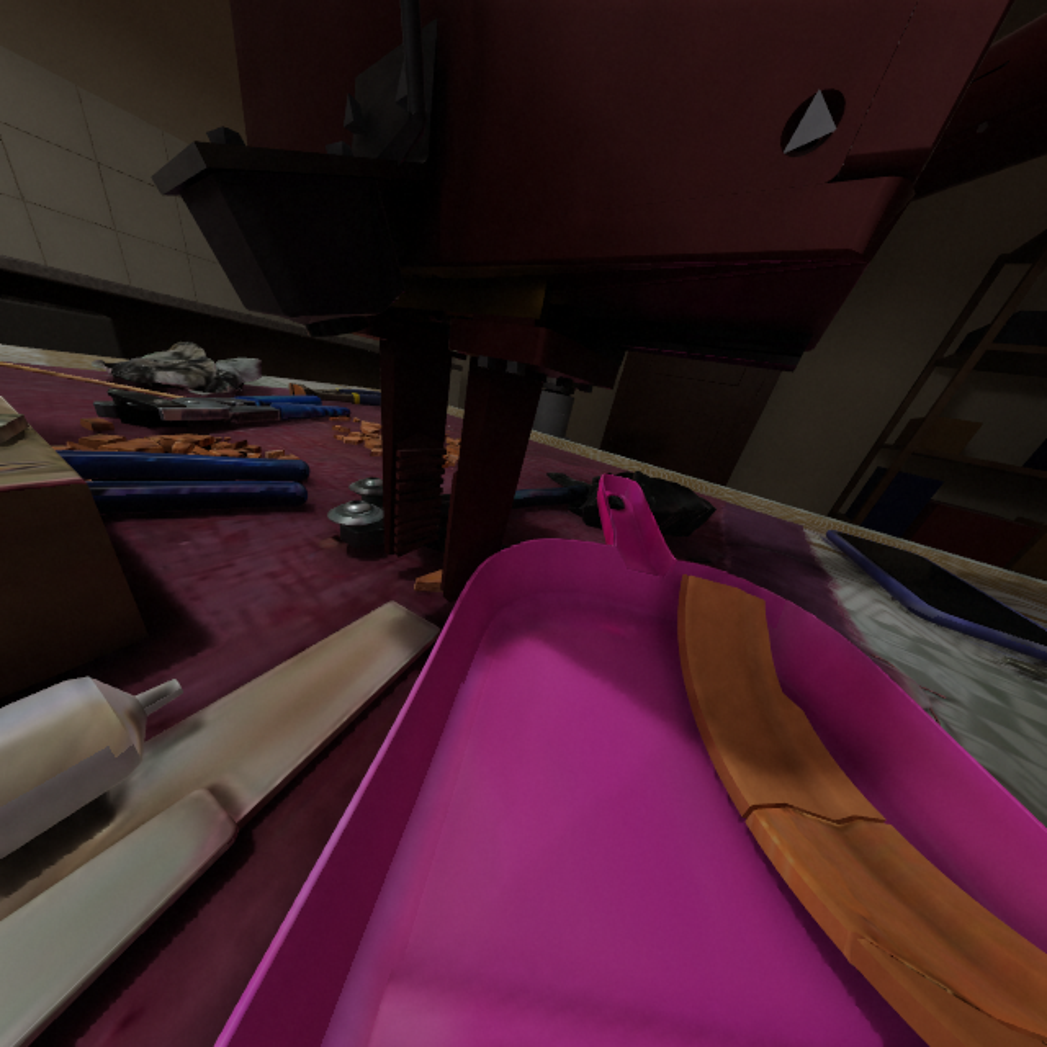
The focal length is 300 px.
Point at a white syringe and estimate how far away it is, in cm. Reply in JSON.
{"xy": [79, 740], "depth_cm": 4.6}
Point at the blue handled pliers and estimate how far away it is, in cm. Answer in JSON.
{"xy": [257, 489], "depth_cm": 14.6}
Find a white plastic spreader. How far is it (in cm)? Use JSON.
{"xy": [197, 828], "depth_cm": 5.0}
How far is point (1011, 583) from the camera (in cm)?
30.4
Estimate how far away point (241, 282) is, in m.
0.053
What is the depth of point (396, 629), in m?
0.097
